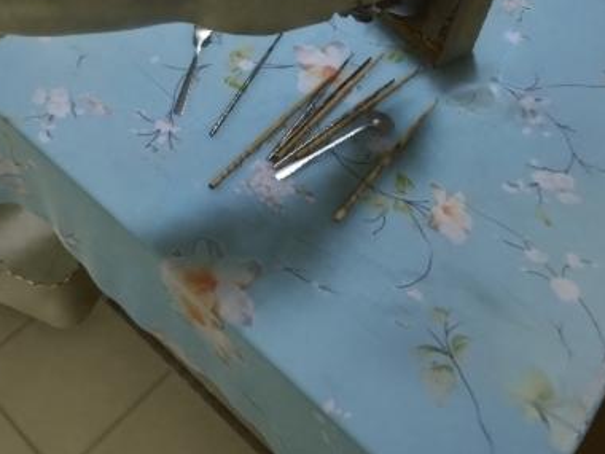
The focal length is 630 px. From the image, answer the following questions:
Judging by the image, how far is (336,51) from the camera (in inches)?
33.69

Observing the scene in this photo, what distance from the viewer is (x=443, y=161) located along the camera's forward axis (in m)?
0.772

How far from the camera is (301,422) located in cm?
64.3

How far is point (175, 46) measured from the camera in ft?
2.699

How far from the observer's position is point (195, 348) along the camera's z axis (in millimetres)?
741

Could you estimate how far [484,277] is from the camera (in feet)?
2.261

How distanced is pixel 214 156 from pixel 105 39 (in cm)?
24.4

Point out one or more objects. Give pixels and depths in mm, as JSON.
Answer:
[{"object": "bamboo chopstick", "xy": [405, 139], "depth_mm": 775}, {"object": "silver spoon", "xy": [284, 172], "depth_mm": 730}]

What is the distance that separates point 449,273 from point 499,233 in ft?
0.275

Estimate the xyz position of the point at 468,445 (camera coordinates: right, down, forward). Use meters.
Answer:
(0.147, 0.193, 0.595)

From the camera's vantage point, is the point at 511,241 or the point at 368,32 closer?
the point at 511,241

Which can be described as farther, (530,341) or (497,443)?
(530,341)

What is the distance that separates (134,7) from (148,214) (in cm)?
28.1

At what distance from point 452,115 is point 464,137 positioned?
1.48 inches

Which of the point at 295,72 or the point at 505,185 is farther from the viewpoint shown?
the point at 295,72

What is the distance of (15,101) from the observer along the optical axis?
74.0 centimetres

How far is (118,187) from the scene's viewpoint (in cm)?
69.3

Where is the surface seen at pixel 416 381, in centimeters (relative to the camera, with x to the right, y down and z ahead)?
(10.6, 14.4, 62.0)
